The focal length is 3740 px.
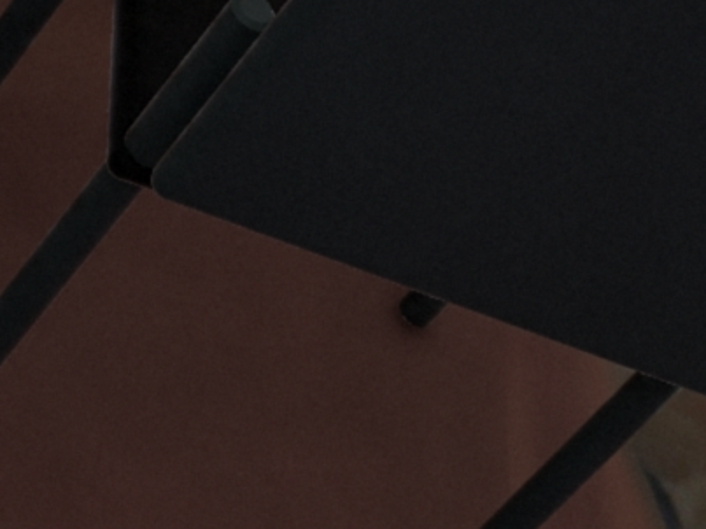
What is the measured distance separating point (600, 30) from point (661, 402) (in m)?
0.470

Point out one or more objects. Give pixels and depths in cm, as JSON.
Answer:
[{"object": "black chair", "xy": [607, 97], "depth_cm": 246.9}]

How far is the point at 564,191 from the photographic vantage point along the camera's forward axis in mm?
2542

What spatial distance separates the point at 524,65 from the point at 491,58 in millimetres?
23

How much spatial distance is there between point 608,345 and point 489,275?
0.117 metres

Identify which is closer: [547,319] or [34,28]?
[547,319]

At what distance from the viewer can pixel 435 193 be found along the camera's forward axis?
2543 mm

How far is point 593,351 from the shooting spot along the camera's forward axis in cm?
267.5

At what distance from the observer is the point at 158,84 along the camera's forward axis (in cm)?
265.2

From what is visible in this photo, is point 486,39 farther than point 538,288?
No

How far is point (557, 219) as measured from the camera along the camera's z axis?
2.564 m

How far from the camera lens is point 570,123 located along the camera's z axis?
2.489 metres

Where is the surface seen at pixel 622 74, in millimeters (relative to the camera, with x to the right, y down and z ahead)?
(177, -125, 2452)

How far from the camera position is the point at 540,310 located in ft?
8.660

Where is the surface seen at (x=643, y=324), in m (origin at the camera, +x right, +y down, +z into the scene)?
(0.206, 0.043, 2.652)

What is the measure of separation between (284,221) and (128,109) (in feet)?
0.485

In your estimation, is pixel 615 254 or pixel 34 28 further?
pixel 34 28

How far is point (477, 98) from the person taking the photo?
2470 mm
